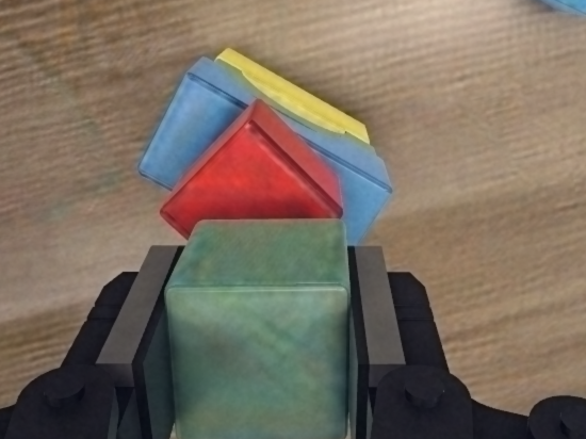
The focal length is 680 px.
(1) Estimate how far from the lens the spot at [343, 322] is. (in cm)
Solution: About 10.8 centimetres.
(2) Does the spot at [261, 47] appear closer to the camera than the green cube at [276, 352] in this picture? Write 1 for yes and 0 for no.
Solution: 0
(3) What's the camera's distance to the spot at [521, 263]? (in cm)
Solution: Around 27.9 centimetres.
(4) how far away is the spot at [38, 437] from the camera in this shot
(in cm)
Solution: The spot at [38, 437] sits about 8.3 centimetres away.
